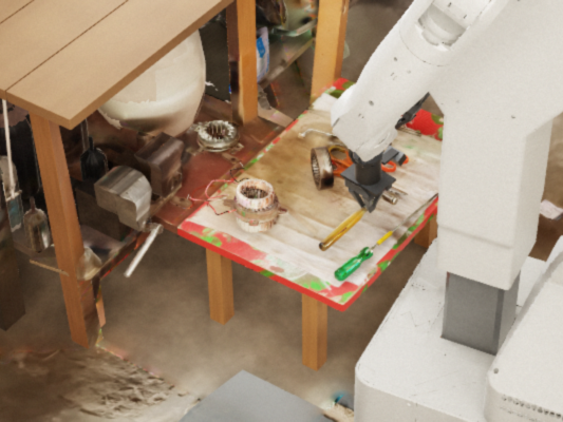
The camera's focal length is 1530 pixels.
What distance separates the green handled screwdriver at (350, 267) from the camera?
3.21 metres.
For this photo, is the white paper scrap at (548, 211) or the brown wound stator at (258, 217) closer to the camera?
The brown wound stator.
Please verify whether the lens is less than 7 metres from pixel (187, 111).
Yep.
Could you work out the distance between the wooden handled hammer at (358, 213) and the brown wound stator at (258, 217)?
0.22 metres.
